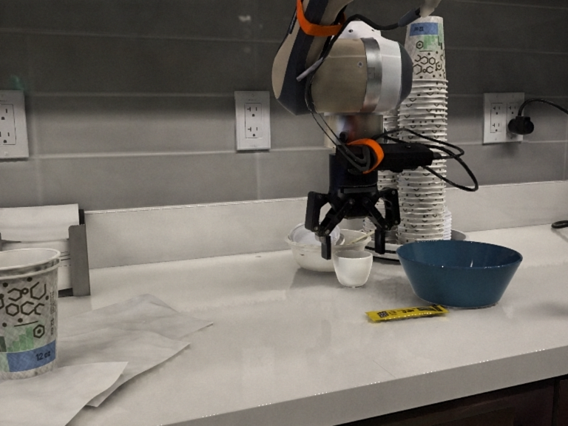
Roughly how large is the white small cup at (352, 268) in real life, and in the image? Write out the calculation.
True size ≈ 5.5 cm
Edge pixels: (335, 268), (370, 268)
Size in pixels = 370 - 335 = 35 px
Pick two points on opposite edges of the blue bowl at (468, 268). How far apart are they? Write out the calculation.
True size ≈ 14.6 cm
Edge pixels: (405, 273), (514, 273)
Size in pixels = 514 - 405 = 109 px
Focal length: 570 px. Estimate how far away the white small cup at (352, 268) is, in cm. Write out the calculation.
Depth = focal length × true size / size in pixels = 570 × 5.5 / 35 = 89.6 cm
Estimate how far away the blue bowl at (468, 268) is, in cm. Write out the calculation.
Depth = focal length × true size / size in pixels = 570 × 14.6 / 109 = 76.3 cm
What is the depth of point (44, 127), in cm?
98.5
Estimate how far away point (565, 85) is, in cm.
138.5
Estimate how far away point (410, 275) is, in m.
0.808
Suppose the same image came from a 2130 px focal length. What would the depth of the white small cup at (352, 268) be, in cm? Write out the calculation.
Depth = focal length × true size / size in pixels = 2130 × 5.5 / 35 = 334.7 cm
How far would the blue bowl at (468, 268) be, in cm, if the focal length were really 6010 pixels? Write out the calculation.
Depth = focal length × true size / size in pixels = 6010 × 14.6 / 109 = 805.0 cm
